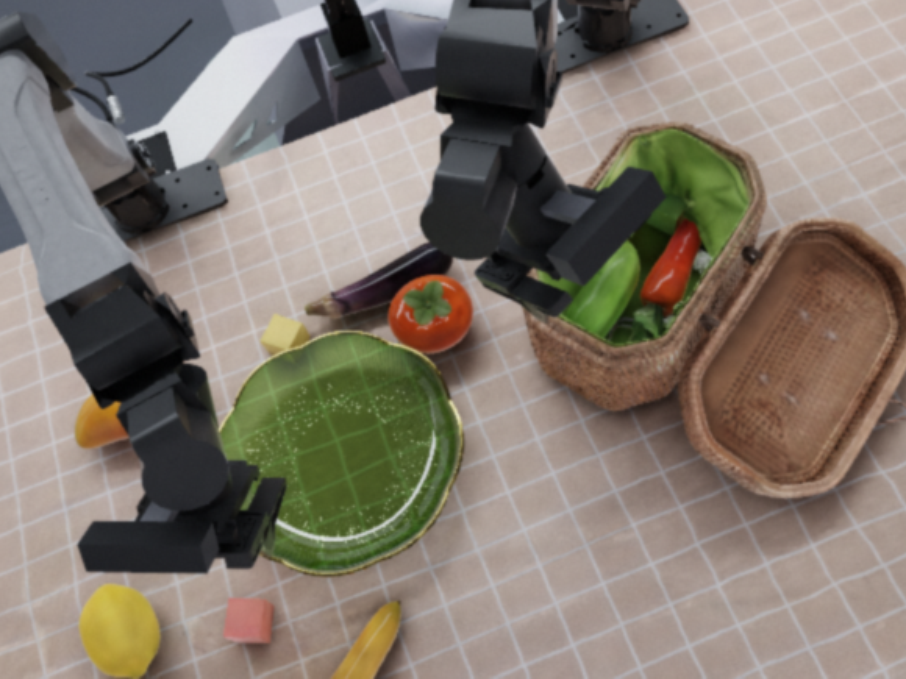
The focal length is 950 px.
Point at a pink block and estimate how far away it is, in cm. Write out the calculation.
Pixel: (256, 628)
Endpoints: (226, 617), (271, 622)
Span in pixels = sqrt((271 - 226)^2 + (622 - 617)^2) = 45 px
Real span: about 4.2 cm
Distance = focal length * real span / span in pixels = 950 * 4.2 / 45 = 88.7 cm
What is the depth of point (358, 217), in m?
1.09
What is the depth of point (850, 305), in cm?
91.8
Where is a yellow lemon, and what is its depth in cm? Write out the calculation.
Pixel: (107, 640)
Endpoints: (82, 609), (156, 652)
Span in pixels = sqrt((156 - 82)^2 + (652 - 609)^2) = 86 px
Real span: about 7.8 cm
Distance = focal length * real span / span in pixels = 950 * 7.8 / 86 = 86.2 cm
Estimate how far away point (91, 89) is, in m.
2.24
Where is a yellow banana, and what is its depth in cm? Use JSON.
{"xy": [363, 665], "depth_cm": 83.6}
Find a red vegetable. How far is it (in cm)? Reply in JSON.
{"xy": [663, 280], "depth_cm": 95.1}
